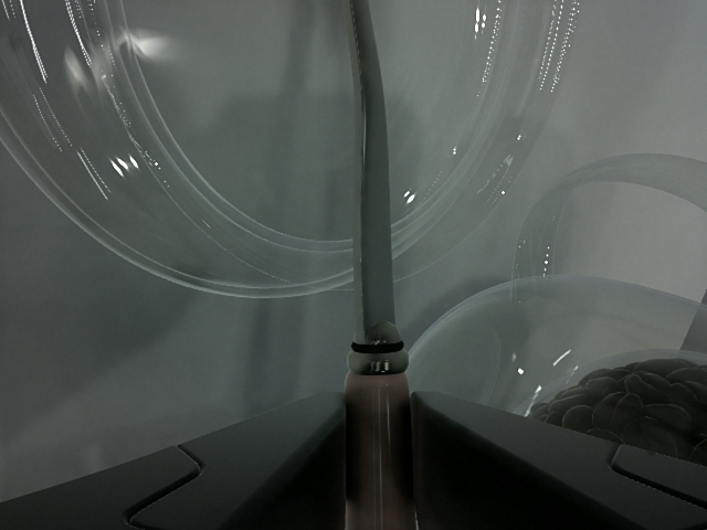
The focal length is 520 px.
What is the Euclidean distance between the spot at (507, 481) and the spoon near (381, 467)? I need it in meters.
Around 0.032 meters.
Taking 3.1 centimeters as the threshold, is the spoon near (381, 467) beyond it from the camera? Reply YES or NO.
YES.
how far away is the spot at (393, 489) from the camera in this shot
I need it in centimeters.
Around 6.7 centimeters.
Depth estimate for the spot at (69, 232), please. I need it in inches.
Around 2.8 inches.
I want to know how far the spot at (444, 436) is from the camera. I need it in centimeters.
Around 5.2 centimeters.
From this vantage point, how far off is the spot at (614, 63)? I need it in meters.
Around 0.148 meters.
